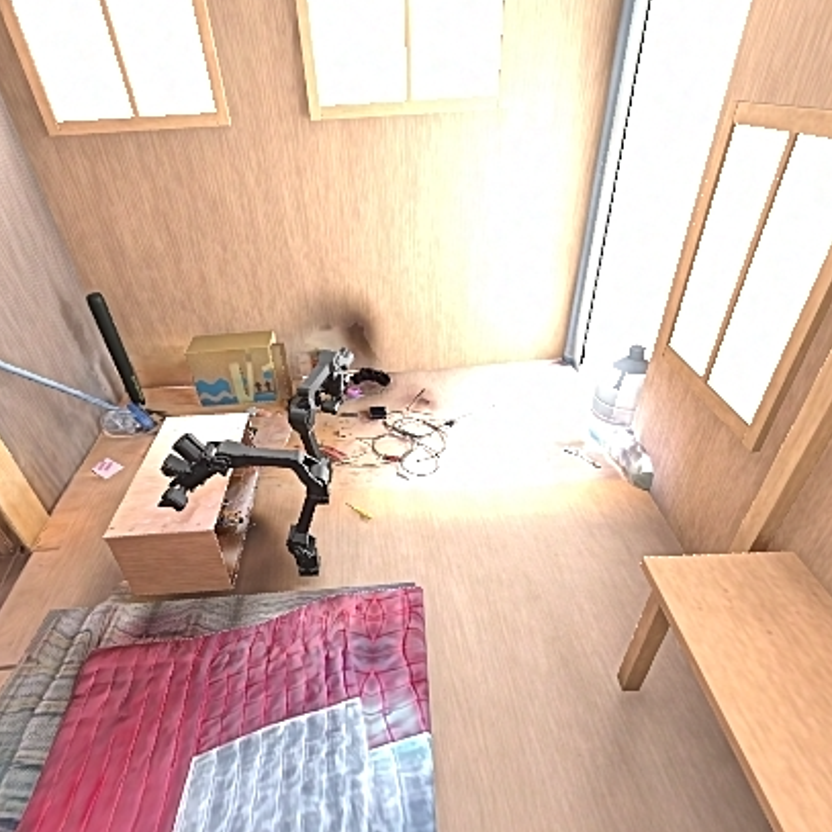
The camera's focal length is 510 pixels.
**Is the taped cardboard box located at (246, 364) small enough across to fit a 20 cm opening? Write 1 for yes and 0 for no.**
0

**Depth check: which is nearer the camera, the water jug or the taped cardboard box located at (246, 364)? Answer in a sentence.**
Measured from the camera, the closer of the water jug and the taped cardboard box located at (246, 364) is the water jug.

